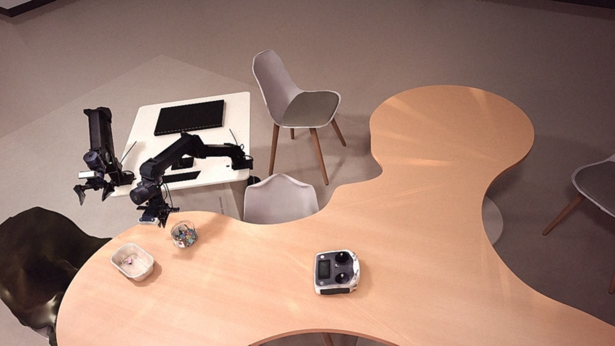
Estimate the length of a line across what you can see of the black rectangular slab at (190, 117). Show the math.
Actual size ≈ 38.1 cm
Edge pixels: (157, 122), (223, 113)
Size in the image = √((223 - 157)² + (122 - 113)²) = 67 px
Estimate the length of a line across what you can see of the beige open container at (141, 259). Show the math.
Actual size ≈ 11.8 cm
Edge pixels: (123, 273), (143, 249)
Size in the image = √((143 - 123)² + (273 - 249)²) = 31 px
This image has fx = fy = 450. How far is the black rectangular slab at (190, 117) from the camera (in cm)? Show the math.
Distance = focal length · actual size / size in the image = 450 · 38.1 / 67 = 255.9 cm
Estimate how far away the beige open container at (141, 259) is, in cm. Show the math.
Distance = focal length · actual size / size in the image = 450 · 11.8 / 31 = 171.3 cm
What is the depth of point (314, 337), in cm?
232.8
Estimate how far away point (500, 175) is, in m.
2.018
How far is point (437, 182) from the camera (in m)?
2.001
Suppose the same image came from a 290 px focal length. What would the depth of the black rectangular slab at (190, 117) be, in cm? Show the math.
Distance = focal length · actual size / size in the image = 290 · 38.1 / 67 = 164.9 cm
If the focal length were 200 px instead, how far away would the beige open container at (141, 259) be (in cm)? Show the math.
Distance = focal length · actual size / size in the image = 200 · 11.8 / 31 = 76.1 cm
